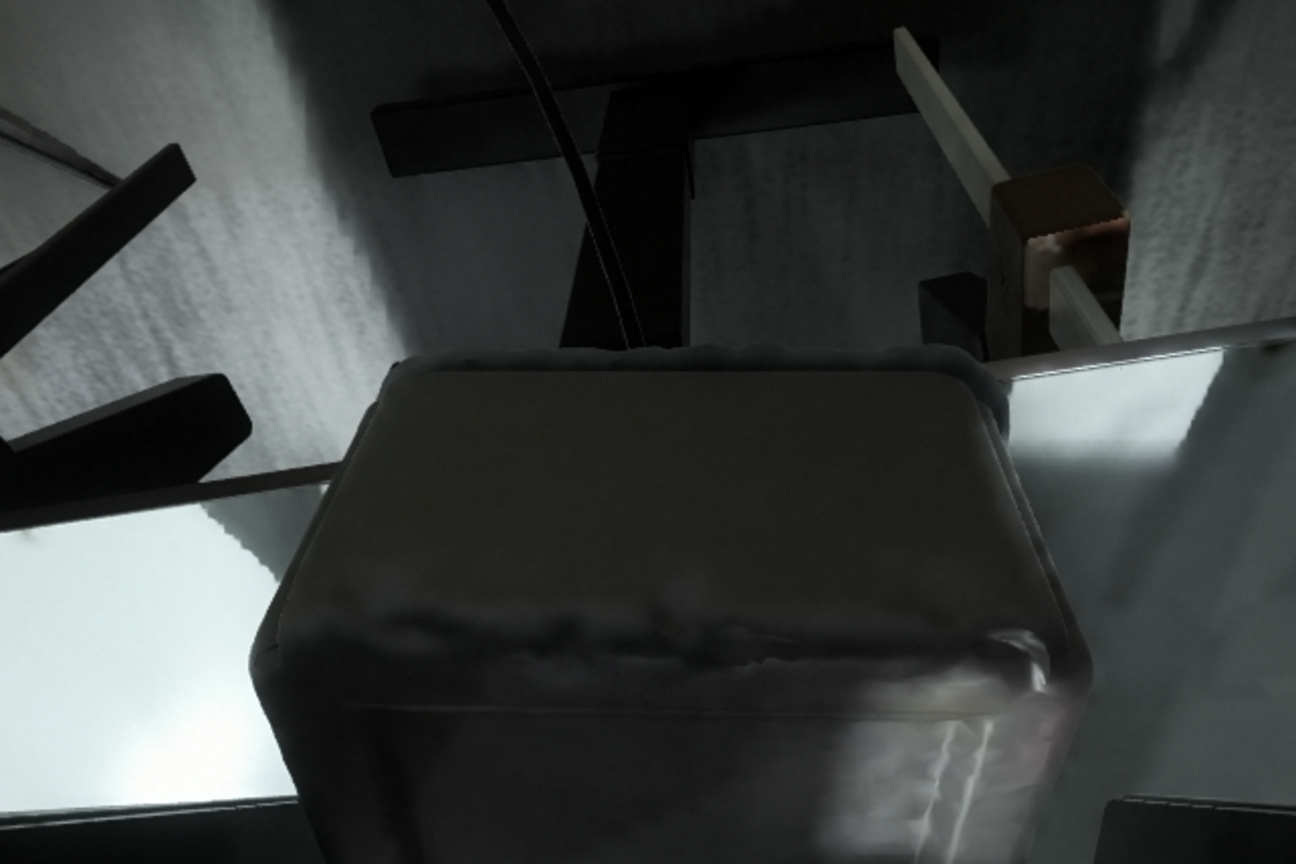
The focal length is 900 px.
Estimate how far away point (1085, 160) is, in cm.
104.9
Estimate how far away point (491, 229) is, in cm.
108.6
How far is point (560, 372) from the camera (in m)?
0.069
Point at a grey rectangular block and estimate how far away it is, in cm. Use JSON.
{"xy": [487, 693], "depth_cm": 5.1}
